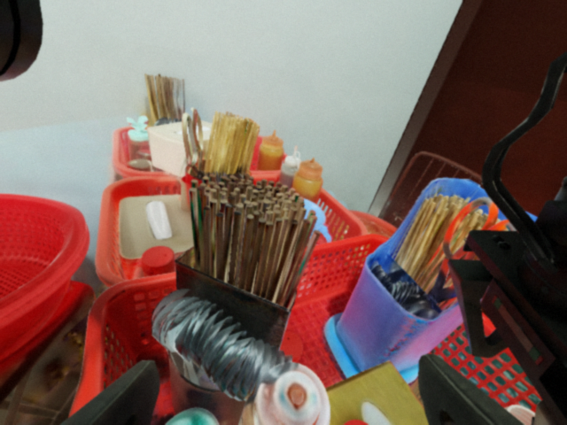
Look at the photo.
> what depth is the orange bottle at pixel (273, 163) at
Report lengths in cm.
70
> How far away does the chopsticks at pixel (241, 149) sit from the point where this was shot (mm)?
508
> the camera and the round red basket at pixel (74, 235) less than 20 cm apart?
no
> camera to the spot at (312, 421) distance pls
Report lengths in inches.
7
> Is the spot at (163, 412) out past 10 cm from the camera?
yes
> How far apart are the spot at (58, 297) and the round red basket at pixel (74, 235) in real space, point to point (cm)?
12
